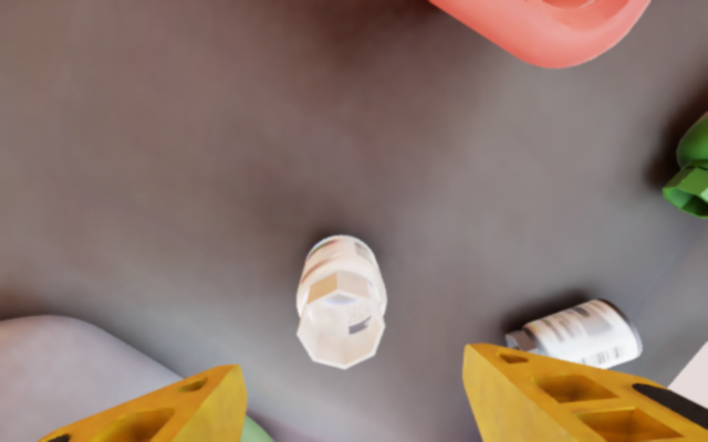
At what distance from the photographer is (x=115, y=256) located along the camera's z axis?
0.162 metres

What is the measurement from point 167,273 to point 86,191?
0.052 metres

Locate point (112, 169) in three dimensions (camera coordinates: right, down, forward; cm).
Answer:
(-11.0, -2.3, 15.3)

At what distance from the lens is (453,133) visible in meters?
0.157

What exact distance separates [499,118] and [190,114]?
0.141m

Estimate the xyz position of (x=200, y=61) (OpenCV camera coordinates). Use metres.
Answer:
(-0.066, -0.069, 0.145)

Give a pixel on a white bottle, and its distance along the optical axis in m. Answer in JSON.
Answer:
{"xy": [340, 323], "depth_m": 0.151}

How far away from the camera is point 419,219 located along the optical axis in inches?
6.49

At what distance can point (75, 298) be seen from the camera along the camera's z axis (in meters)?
0.165

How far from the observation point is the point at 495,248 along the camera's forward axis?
0.170 m

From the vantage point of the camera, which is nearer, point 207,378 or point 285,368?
point 207,378

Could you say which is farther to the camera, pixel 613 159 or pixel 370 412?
pixel 370 412

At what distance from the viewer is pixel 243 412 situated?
8.9 cm

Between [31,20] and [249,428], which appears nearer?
[31,20]

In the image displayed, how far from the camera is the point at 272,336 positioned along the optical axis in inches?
6.88

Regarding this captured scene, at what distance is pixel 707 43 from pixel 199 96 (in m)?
0.232

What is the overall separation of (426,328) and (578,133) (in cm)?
12.2

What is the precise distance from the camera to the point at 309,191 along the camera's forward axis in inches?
6.28
